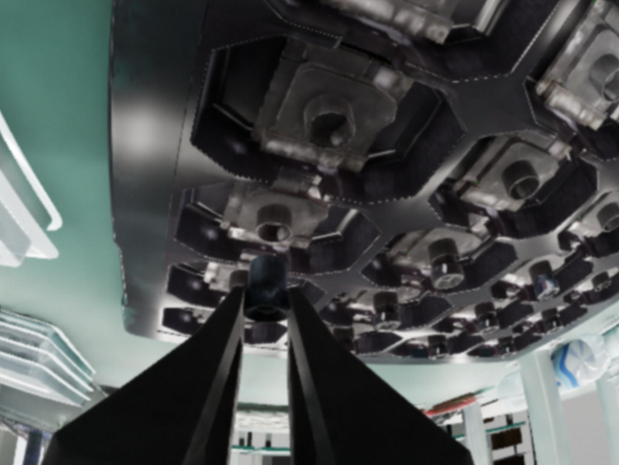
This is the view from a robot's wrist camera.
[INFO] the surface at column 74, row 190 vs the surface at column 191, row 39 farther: The surface at column 74, row 190
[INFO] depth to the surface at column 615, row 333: 33.1 centimeters
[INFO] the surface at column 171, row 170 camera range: 11.0 centimeters
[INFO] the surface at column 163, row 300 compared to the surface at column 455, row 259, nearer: The surface at column 455, row 259
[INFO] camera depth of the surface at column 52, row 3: 7.8 centimeters
